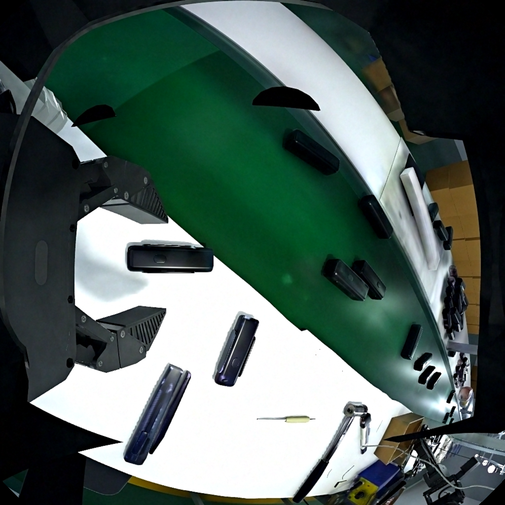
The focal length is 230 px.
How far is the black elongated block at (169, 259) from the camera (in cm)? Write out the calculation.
Actual size ≈ 3.0 cm
Opposite edges: (169, 273), (170, 244)
Size in pixels = √((170 - 169)² + (273 - 244)²) = 29 px
Depth = focal length × actual size / size in pixels = 230 × 3.0 / 29 = 23.8 cm
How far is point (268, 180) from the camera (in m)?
0.32
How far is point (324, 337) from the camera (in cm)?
35.9
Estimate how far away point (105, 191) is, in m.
0.10
